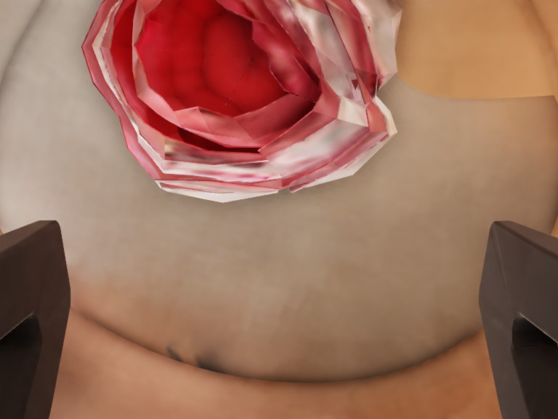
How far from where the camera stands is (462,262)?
0.584 ft

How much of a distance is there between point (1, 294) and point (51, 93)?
3.57 inches

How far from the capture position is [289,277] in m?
0.18

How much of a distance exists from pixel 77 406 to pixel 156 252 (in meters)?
0.04

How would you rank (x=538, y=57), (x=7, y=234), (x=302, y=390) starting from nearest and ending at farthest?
(x=7, y=234) → (x=538, y=57) → (x=302, y=390)

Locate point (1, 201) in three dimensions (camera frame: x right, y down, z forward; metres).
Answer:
(-0.065, -0.002, 0.176)

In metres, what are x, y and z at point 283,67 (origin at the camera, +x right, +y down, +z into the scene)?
(0.001, -0.023, 0.123)

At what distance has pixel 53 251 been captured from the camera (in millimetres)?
102

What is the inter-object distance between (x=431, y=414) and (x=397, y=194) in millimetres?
51

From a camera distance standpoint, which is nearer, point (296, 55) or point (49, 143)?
point (296, 55)

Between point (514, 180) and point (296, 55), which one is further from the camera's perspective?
point (514, 180)

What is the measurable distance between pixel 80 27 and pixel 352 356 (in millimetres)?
101

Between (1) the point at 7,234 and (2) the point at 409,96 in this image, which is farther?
(2) the point at 409,96

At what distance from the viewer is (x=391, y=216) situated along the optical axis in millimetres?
175

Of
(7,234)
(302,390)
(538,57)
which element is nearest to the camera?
(7,234)

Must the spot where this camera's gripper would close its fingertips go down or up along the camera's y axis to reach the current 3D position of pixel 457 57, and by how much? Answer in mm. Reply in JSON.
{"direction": "up", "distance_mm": 40}

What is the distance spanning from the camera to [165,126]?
0.15 metres

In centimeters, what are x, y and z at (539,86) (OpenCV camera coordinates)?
(5.7, -2.7, 16.5)

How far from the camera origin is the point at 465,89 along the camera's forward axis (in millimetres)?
165

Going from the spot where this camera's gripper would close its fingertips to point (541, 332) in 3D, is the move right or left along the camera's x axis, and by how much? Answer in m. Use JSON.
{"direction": "right", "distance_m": 0.034}

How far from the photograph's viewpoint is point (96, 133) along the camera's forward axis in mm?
168

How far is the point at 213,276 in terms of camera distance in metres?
0.18

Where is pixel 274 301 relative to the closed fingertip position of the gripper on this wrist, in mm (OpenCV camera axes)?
(-1, 15, 75)

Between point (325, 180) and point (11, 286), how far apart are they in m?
0.07

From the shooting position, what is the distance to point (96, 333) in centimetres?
18.5

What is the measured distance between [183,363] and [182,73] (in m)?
0.08

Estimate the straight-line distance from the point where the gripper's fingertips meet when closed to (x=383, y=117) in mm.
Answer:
41
